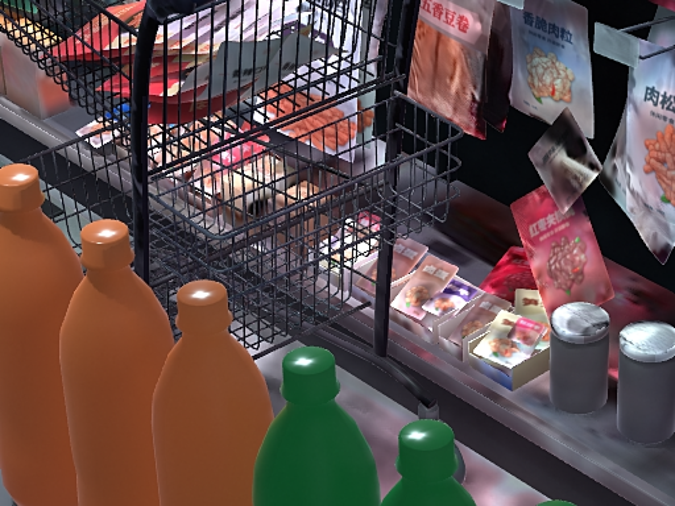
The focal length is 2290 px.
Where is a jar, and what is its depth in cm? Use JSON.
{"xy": [588, 366], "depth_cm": 337.6}
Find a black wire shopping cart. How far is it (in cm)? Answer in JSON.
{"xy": [157, 9], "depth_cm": 278.3}
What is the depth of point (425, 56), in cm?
360.2
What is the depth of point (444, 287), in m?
3.64
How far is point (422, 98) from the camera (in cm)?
364.0
